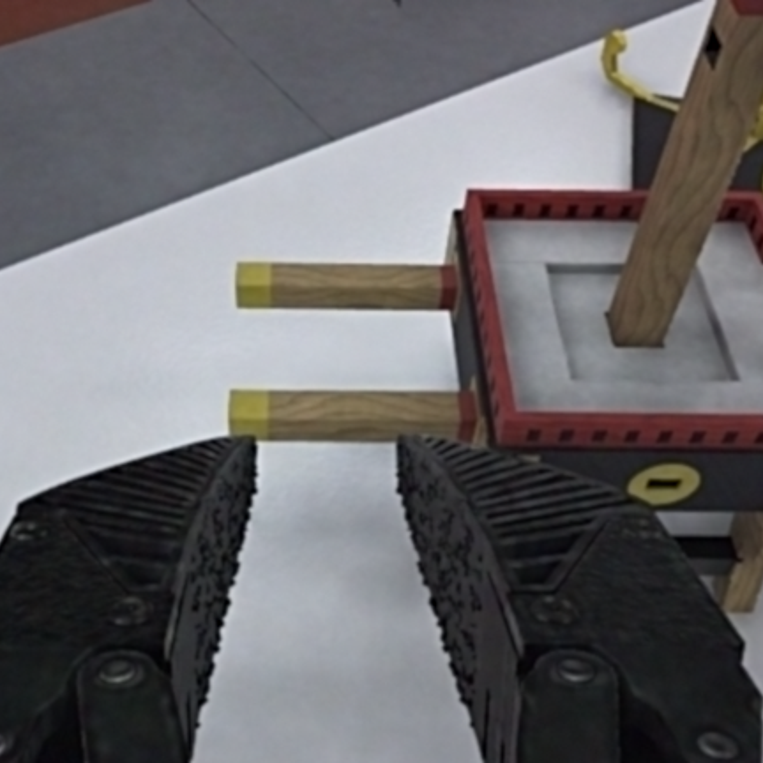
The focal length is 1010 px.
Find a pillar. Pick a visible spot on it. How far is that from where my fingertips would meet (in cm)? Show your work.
Where the fingertips would meet: pixel (326, 467), depth ≈ 18.6 cm
Pillar: pixel (682, 198), depth ≈ 29.9 cm
Forward = object depth − fingertip depth = 29.9 − 18.6 = 11.3 cm
Right of the fingertips ≈ 10.8 cm
Down from the fingertips ≈ -7.0 cm
Distance = √(forward² + right² + down²) = √(11.3² + 10.8² + (-7.0)²) = 17.1 cm
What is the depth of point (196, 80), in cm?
201.2
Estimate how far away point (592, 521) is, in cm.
13.7
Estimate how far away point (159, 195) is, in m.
1.77
